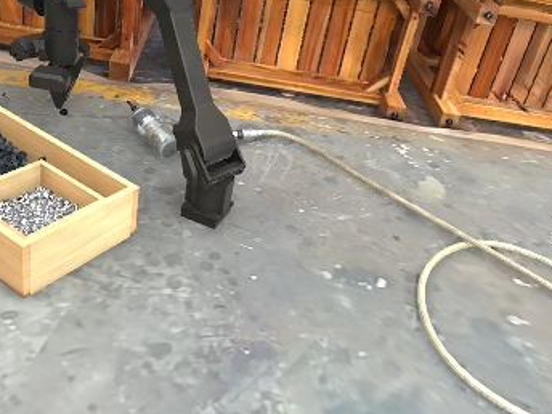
* **the point at column 252, row 93 depth (from camera) (metres):** 1.4
* **Euclidean the point at column 10, row 318–the point at column 209, row 178 (metres):** 0.3
* **the point at column 10, row 318 compared to the point at column 366, row 125, nearer:** point at column 10, row 318
* **relative depth the point at column 39, row 23 wrt the point at column 209, row 178 (metres):** 0.5
* **the point at column 305, row 71 camera range (metres):** 1.5
* **the point at column 5, row 368 distance from lens (metres):** 0.7
* **Euclidean the point at column 39, row 23–the point at column 366, row 125 (metres):** 0.8
